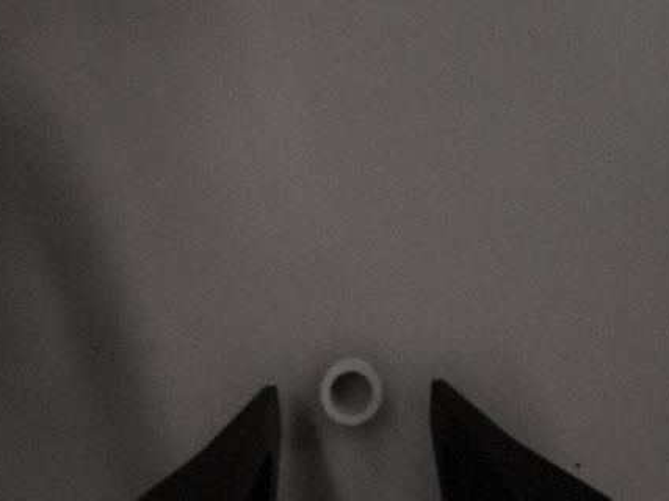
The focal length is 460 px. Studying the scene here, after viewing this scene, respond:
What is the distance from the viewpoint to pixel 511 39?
0.143 metres

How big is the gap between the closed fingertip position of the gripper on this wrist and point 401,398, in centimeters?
2.4

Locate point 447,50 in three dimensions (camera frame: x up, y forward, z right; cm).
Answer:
(6.2, 14.3, 3.5)

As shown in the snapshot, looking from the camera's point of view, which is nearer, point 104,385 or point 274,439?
point 274,439

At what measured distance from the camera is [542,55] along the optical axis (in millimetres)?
142

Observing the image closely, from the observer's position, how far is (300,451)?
13.2 cm

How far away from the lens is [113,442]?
13.4 cm

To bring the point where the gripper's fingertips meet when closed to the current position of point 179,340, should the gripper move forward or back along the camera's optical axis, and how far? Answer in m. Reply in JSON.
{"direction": "forward", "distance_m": 0.022}

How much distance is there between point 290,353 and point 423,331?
39 millimetres

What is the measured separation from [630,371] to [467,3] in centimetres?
12.3

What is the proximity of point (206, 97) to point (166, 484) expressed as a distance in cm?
11.2

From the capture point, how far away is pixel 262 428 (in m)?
0.093

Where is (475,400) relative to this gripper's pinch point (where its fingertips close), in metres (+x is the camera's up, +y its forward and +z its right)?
(-0.006, 0.018, 0.036)

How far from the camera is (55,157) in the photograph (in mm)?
143

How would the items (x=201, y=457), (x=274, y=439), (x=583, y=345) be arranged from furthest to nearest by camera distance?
(x=583, y=345)
(x=274, y=439)
(x=201, y=457)

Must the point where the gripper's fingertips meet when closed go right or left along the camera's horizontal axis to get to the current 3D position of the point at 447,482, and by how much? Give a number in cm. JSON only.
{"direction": "right", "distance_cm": 1.9}

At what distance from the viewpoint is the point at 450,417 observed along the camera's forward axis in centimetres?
9.1

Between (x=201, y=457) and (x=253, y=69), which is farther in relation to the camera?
(x=253, y=69)

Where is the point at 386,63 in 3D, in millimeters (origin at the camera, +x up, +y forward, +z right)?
(58, 143, 16)

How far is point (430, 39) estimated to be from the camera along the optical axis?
0.144 meters

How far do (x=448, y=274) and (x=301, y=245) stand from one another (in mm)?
45

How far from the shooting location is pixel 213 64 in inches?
5.70

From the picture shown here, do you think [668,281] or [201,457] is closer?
[201,457]

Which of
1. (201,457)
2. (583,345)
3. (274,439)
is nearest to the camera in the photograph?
(201,457)

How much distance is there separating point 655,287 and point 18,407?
0.189 meters

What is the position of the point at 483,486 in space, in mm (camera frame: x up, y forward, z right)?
(-38, 74, 24)

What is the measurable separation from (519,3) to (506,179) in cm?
5.7
